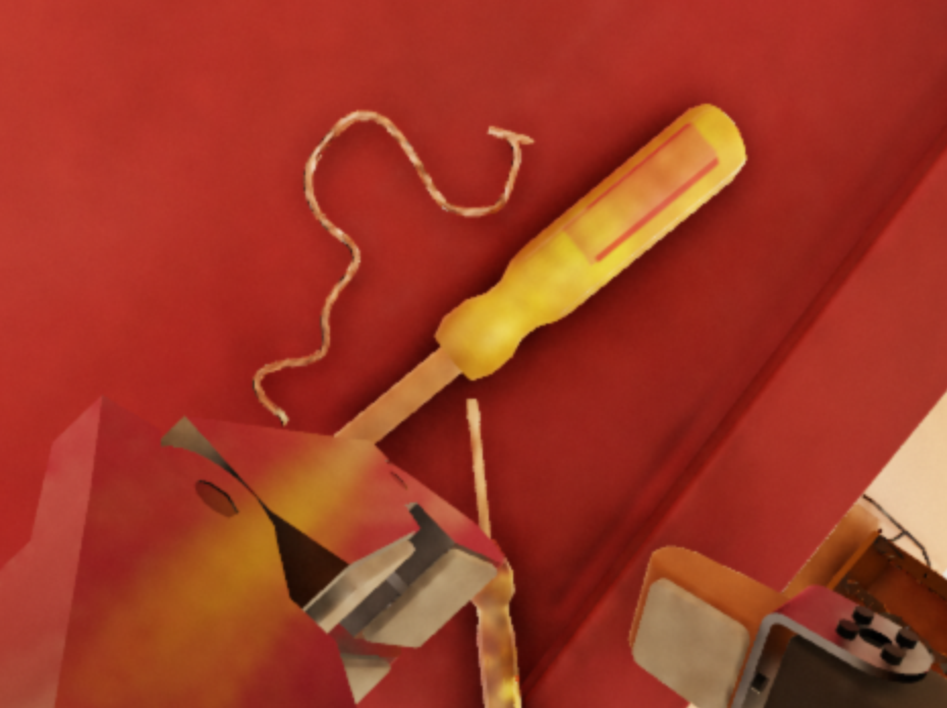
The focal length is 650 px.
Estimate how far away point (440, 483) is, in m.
0.19
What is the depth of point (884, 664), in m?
0.12
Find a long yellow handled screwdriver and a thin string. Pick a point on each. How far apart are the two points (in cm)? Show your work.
Long yellow handled screwdriver: at (689, 171), depth ≈ 15.4 cm
Thin string: at (394, 133), depth ≈ 15.8 cm
Difference in the image plane ≈ 7.2 cm
Depth difference = 15.8 - 15.4 = 0.4 cm
Total distance = √(difference in the image plane² + depth difference²) = √(7.2² + 0.4²) = 7.2 cm
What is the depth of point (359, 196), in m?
0.16
